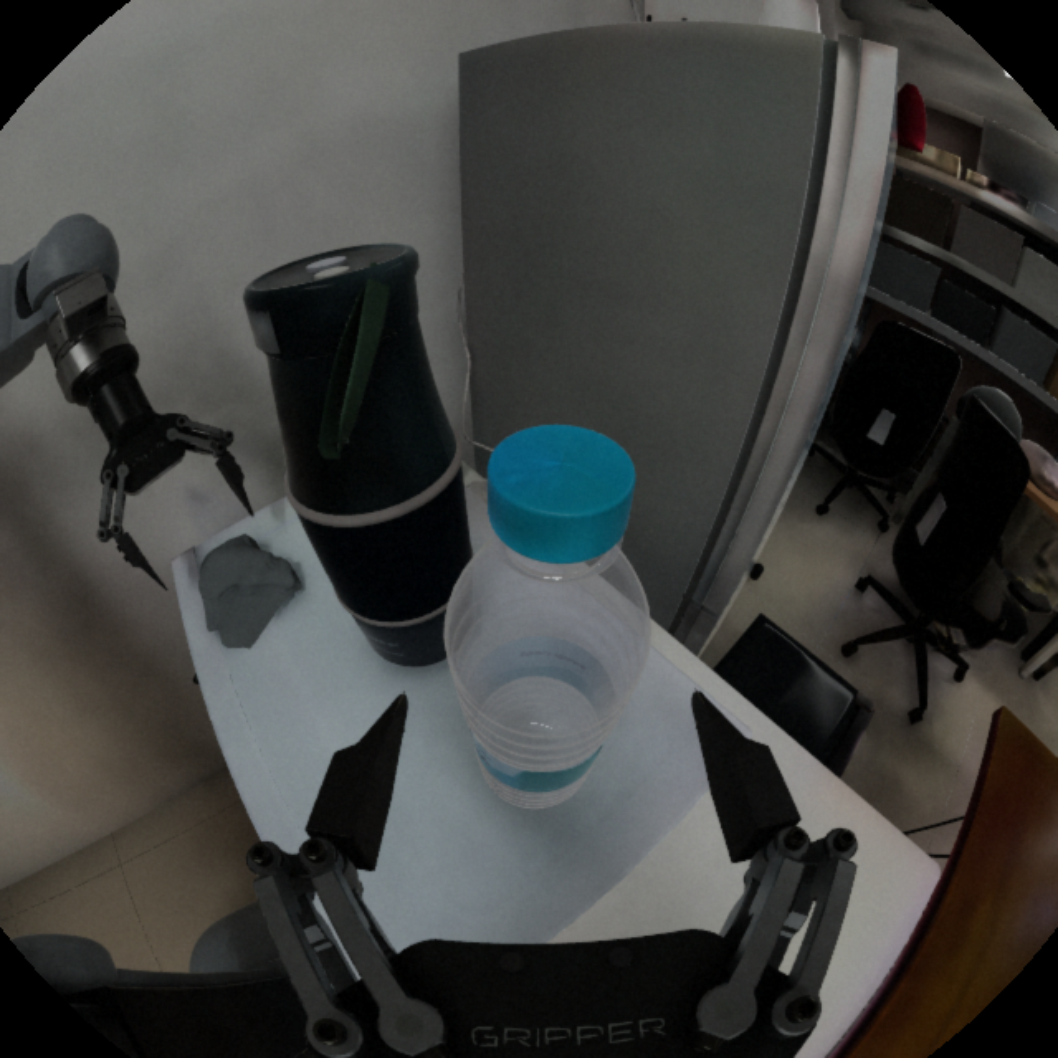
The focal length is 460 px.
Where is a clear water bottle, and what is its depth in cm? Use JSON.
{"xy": [564, 685], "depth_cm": 11.0}
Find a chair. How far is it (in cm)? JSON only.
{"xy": [936, 572], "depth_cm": 96.0}
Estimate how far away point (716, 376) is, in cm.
48.3
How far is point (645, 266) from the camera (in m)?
0.461
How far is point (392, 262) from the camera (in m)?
0.140
